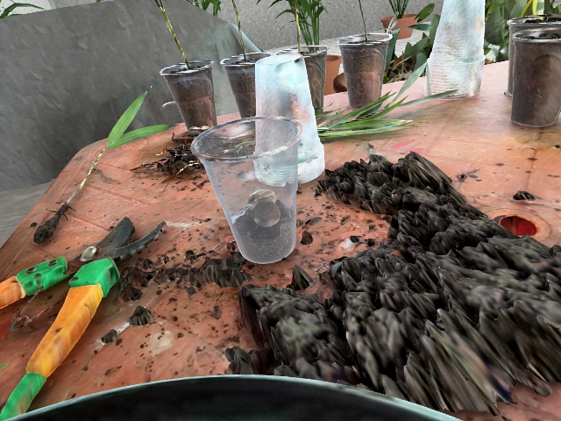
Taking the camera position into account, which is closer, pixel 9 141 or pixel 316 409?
pixel 316 409

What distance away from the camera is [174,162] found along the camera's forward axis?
0.44 metres

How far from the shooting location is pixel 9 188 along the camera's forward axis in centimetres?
73.7

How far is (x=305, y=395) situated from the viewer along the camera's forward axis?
0.07 m

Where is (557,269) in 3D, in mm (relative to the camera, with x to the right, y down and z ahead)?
(149, 32, 197)

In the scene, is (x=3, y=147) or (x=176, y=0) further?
(x=3, y=147)

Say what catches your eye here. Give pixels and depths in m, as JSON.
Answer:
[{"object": "clear plastic cup", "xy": [263, 160], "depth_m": 0.210}]

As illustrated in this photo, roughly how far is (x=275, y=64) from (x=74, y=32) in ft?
1.70

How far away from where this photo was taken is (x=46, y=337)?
21.0cm

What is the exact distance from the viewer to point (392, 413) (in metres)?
0.07

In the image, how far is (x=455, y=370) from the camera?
0.16m

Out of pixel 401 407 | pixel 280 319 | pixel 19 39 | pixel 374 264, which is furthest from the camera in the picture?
pixel 19 39

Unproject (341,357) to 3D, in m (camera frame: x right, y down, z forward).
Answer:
(0.030, 0.073, 0.183)

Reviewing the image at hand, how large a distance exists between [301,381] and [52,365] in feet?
0.61

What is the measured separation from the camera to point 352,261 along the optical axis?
0.23 m

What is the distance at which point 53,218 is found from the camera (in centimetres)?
34.6

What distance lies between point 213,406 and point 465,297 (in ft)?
0.49

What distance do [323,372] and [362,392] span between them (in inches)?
4.28
